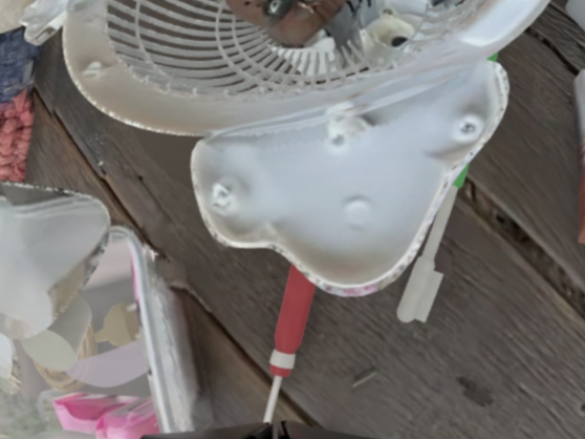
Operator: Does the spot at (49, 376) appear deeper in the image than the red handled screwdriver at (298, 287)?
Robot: Yes.
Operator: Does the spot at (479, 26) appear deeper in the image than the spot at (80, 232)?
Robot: No.
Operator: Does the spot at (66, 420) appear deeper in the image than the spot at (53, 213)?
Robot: Yes.
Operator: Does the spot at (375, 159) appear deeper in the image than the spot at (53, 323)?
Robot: No.
